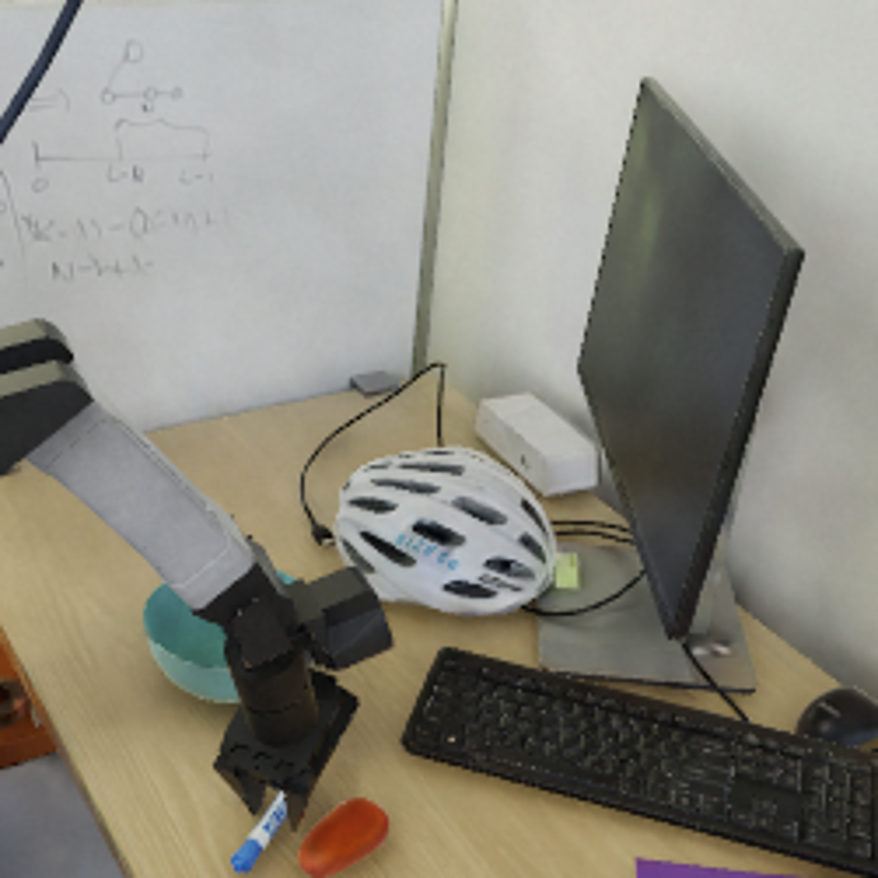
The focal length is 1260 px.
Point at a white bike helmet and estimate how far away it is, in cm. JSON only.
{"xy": [487, 519], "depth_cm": 135.6}
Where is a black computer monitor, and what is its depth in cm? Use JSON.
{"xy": [732, 288], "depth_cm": 99.7}
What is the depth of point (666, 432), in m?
1.131
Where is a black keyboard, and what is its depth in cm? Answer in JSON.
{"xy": [799, 774], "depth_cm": 115.0}
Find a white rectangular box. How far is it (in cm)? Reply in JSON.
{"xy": [505, 418], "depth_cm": 163.4}
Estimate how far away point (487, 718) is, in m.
1.183
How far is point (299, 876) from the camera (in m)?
1.035
